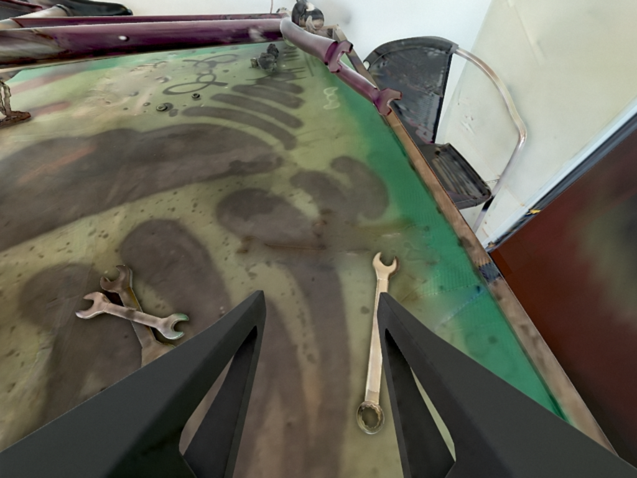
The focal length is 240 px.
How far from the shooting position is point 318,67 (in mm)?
587

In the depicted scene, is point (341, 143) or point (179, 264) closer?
point (179, 264)

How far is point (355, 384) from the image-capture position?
23.9 centimetres

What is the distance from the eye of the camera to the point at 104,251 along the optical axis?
13.15 inches

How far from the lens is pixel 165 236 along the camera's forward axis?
0.34 metres

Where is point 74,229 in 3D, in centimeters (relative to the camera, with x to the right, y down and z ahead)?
(-35.7, -1.3, 35.6)

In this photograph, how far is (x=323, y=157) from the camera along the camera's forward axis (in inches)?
16.37

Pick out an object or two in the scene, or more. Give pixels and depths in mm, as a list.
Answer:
- small double wrench [127,313]: 276 mm

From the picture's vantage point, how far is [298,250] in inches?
12.67

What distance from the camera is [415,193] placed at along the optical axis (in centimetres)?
36.5

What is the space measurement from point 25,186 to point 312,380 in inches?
22.26

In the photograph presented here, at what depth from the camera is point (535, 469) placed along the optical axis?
3.4 centimetres

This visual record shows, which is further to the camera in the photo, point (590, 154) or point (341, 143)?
point (590, 154)

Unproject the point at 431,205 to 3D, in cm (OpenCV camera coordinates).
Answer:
(16.3, -4.8, 35.2)

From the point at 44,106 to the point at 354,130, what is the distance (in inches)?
27.45

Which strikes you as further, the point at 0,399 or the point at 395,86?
the point at 395,86

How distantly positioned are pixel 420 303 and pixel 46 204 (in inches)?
22.63

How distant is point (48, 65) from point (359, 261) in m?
1.00
